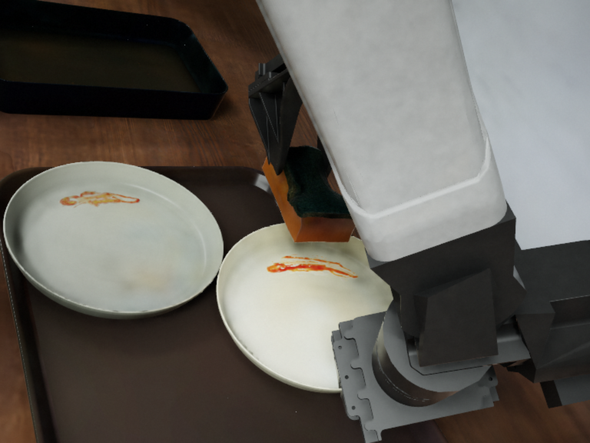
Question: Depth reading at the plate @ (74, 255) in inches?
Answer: ~20.1 inches

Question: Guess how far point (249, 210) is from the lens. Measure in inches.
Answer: ~25.4 inches

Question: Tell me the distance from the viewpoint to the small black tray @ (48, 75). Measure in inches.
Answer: ~27.2 inches

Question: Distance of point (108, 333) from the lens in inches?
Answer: ~18.6 inches

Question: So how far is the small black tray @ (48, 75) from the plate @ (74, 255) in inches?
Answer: ~11.1 inches

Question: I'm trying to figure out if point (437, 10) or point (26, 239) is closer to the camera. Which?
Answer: Point (437, 10)

